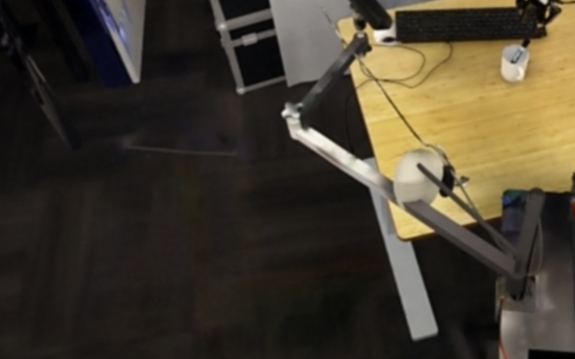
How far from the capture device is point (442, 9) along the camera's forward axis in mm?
2252

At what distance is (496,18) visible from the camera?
7.216 feet

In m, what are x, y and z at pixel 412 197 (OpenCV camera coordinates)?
(0.215, 0.030, 1.297)

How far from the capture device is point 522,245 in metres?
1.26

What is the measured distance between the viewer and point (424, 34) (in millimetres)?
2203

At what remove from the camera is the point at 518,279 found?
1205 millimetres

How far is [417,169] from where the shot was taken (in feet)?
4.20

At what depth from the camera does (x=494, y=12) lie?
7.277 ft

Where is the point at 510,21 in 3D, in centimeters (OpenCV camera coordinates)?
(66.3, -46.3, 218.5)

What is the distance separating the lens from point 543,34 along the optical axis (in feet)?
7.03

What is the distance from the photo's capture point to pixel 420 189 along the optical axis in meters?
1.29
